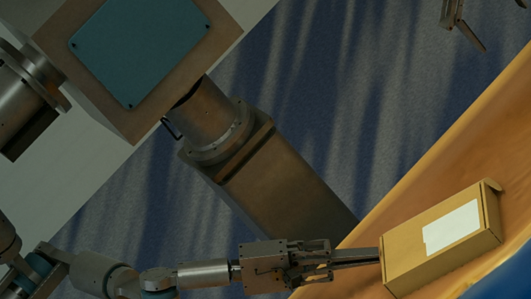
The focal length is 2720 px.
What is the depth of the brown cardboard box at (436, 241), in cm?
449.2
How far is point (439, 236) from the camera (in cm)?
443.6
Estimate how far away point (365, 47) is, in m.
6.40
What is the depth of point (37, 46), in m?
4.39
